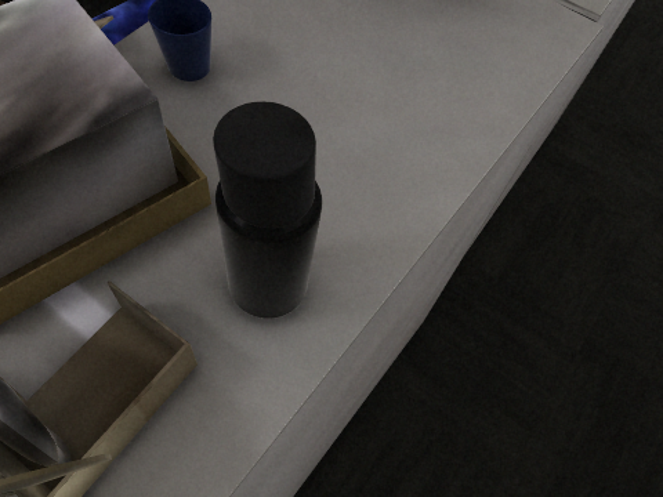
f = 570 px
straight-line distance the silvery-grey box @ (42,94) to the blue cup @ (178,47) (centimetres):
18
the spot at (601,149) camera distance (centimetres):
210
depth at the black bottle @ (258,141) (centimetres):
36
